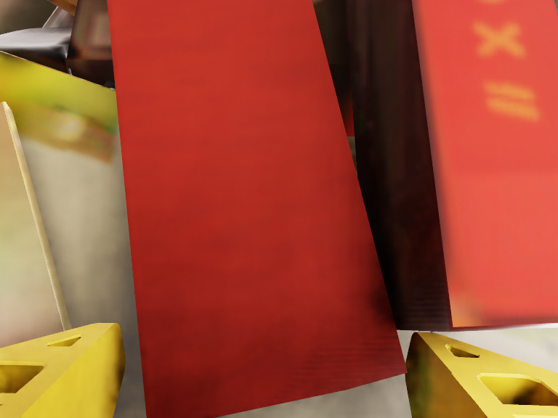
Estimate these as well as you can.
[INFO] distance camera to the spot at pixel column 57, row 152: 12 cm
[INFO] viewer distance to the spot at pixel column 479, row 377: 7 cm
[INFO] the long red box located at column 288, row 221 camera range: 9 cm
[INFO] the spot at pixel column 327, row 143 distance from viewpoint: 9 cm
